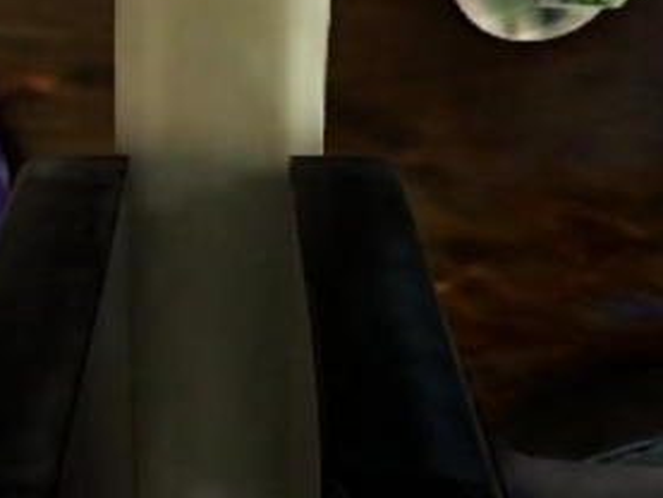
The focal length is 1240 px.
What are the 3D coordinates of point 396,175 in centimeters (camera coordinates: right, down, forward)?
(0.4, -0.4, 6.8)

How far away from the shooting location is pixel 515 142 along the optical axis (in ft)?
1.02

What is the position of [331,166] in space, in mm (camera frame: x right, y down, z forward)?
(0, -5, 68)

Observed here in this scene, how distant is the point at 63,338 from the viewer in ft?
0.17

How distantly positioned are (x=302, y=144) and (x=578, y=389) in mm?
274

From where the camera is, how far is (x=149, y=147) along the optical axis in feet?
0.23

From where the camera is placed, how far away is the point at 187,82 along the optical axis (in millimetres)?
71

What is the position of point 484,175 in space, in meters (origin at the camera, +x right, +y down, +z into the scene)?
(0.038, -0.019, 0.315)

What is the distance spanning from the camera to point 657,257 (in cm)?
32.9

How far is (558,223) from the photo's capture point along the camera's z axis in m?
0.32

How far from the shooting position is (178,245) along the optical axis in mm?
72

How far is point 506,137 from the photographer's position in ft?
1.02

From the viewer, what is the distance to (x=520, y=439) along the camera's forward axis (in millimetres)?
320
